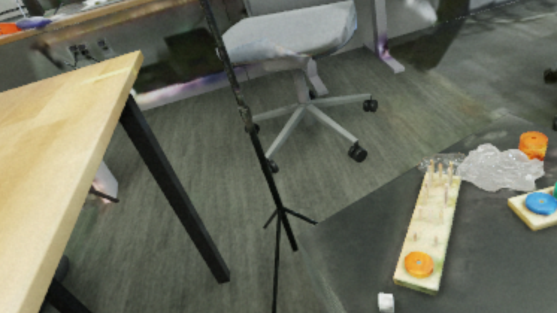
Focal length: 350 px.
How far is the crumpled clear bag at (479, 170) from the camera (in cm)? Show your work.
Actual size ≈ 7.0 cm
Endpoints: (477, 186), (485, 144)
Apparent size = √((485 - 477)² + (186 - 144)²) = 43 px
Distance from the camera = focal length · actual size / apparent size = 350 · 7.0 / 43 = 57.0 cm
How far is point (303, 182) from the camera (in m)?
1.433
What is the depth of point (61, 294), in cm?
102.4
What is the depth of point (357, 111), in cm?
177.8
